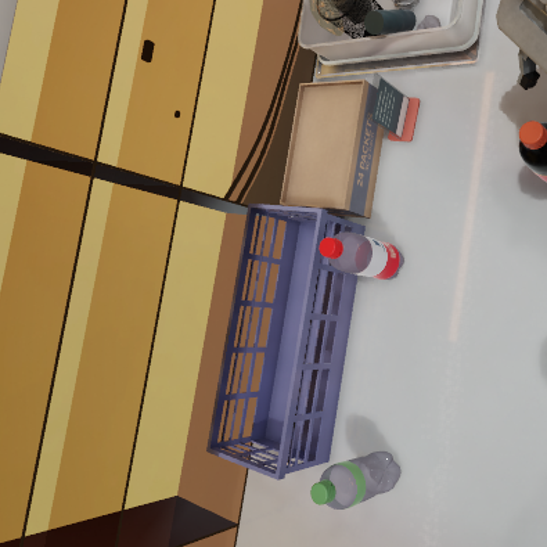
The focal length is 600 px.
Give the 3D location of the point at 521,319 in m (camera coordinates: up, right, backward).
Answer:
(-0.069, 0.379, -0.883)

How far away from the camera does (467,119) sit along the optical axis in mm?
968

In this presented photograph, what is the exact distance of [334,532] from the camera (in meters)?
1.055

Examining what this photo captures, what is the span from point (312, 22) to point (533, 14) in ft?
1.984

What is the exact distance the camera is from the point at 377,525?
100.4 cm

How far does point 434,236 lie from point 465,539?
18.60 inches

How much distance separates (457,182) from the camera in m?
0.969

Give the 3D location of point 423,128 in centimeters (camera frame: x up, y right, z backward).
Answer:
(25.6, 26.5, -102.0)

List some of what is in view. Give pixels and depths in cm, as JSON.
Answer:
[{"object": "blue basket", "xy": [303, 283], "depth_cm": 114.5}, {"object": "water bottle", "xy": [371, 470], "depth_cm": 91.5}, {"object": "card", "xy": [402, 115], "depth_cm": 102.4}]

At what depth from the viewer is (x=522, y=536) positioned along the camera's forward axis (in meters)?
0.855

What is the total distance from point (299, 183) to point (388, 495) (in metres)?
0.552

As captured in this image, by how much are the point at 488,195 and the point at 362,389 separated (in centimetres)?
39.4

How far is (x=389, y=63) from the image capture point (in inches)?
42.29

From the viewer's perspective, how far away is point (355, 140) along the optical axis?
1.001 m

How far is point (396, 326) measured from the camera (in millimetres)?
1016
